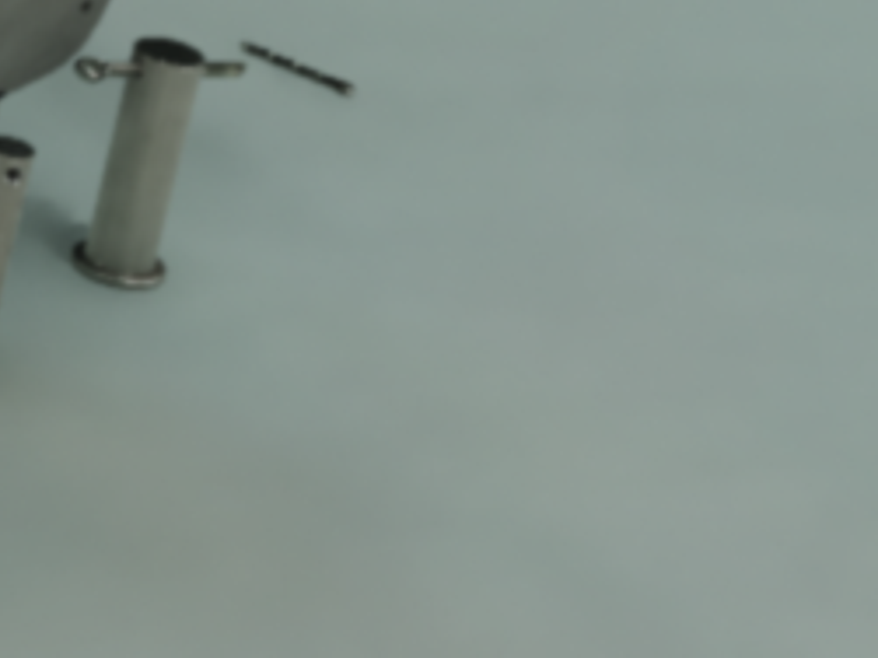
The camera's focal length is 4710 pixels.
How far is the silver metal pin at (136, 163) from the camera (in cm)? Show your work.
True size: about 6.8 cm
Edges: (113, 286), (160, 38)
Size in the image = sqrt((160 - 113)^2 + (286 - 38)^2) = 252 px
Distance = focal length * true size / size in the image = 4710 * 6.8 / 252 = 127.1 cm
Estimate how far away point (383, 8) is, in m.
1.526
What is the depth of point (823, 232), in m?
1.428
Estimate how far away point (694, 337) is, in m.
1.325
